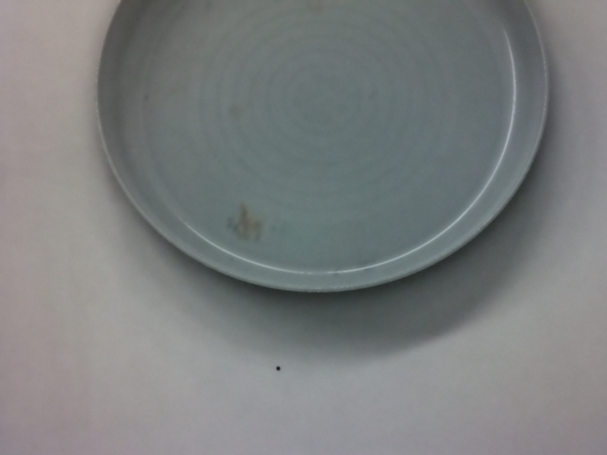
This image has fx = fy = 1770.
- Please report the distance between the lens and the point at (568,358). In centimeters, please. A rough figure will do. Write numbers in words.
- sixty-nine centimetres
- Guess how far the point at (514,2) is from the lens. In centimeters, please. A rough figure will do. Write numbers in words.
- seventy-three centimetres
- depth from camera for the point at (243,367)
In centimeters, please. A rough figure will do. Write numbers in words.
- seventy centimetres
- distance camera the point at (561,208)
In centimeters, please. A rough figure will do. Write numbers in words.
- seventy-one centimetres
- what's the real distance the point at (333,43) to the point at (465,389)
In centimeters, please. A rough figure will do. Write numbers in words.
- sixteen centimetres
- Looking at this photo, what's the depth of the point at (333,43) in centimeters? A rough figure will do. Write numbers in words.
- seventy-four centimetres
